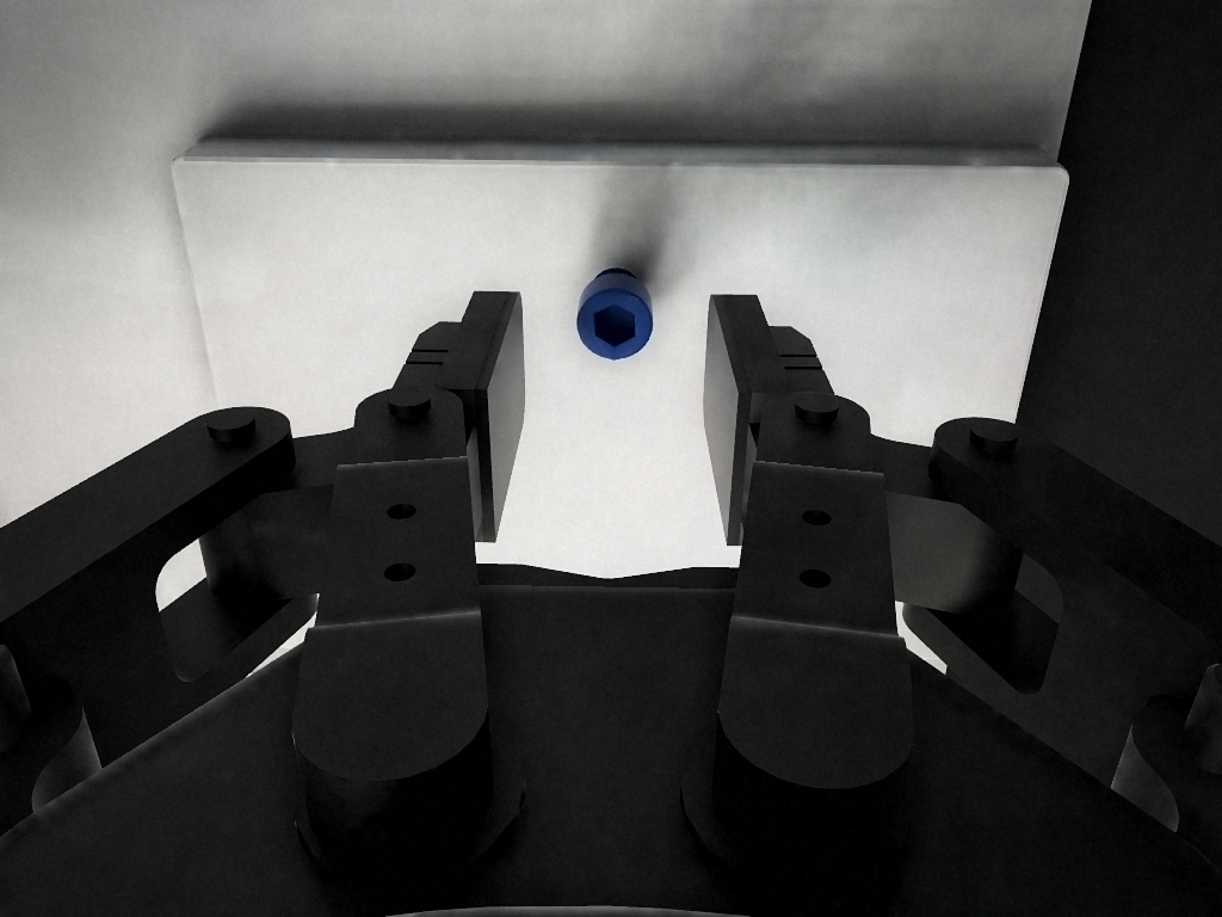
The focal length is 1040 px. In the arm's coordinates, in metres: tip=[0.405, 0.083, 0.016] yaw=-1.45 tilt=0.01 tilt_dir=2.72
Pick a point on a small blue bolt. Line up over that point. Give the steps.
Small blue bolt: pixel (605, 328)
Spot straight below the gripper: (616, 316)
Offset right in the picture: about -0.002 m
Offset up in the picture: about -0.003 m
Picture right, in the arm's axes = (cos(yaw), sin(yaw)) = (cos(-1.45), sin(-1.45)) = (0.121, -0.993)
Picture up, in the arm's axes = (-sin(yaw), cos(yaw)) = (0.993, 0.121)
Move = offset right * picture right + offset up * picture up = -0.002 * (0.121, -0.993) + (-0.003) * (0.993, 0.121) = (-0.003, 0.002) m
Target = tip + move = (0.405, 0.083) + (-0.003, 0.002) = (0.402, 0.085) m
Length of the move = sqrt((-0.003)^2 + 0.002^2) = 0.004 m
Lined up to begin with (within 0.02 m)? 0.004 < 0.02, so yes
